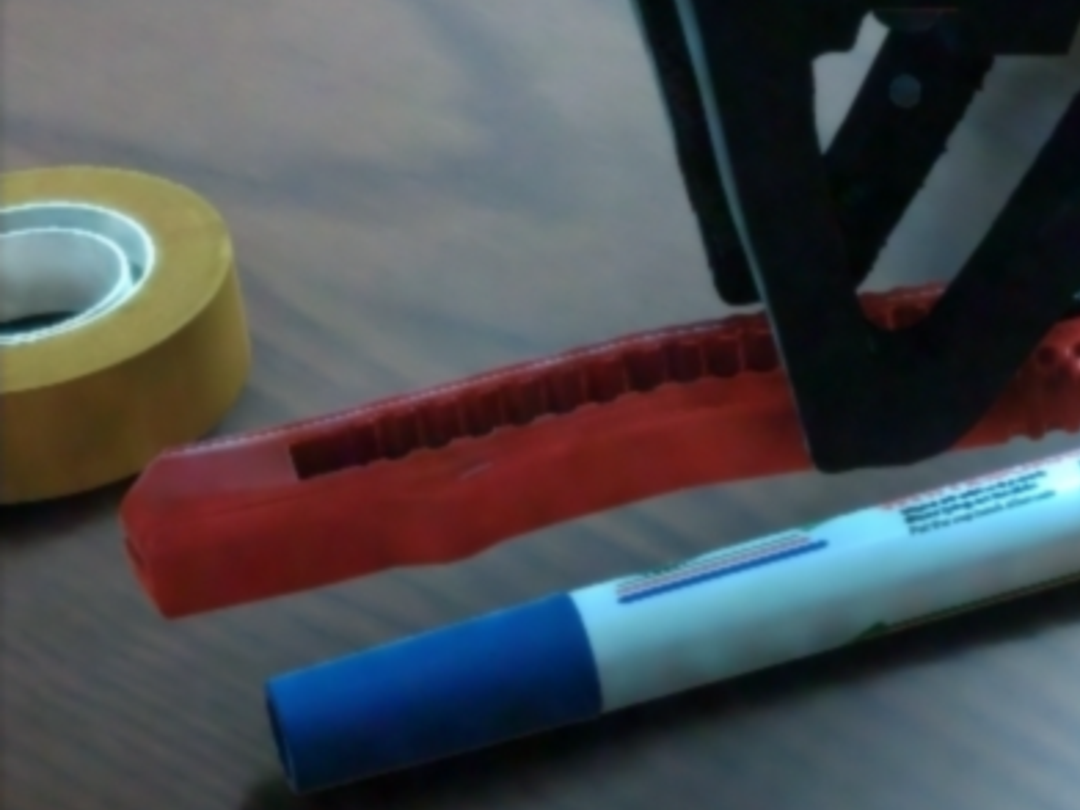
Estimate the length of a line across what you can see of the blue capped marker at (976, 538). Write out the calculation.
True size ≈ 1.5 cm
Edges: (961, 482), (995, 603)
Apparent size = √((995 − 961)² + (603 − 482)²) = 126 px
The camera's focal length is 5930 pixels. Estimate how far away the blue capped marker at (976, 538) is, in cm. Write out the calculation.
Distance from the camera = focal length × true size / apparent size = 5930 × 1.5 / 126 = 70.6 cm
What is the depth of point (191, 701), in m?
0.727
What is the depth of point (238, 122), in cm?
84.2
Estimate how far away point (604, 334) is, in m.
0.787
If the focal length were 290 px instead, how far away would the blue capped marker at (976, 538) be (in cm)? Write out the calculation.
Distance from the camera = focal length × true size / apparent size = 290 × 1.5 / 126 = 3.5 cm
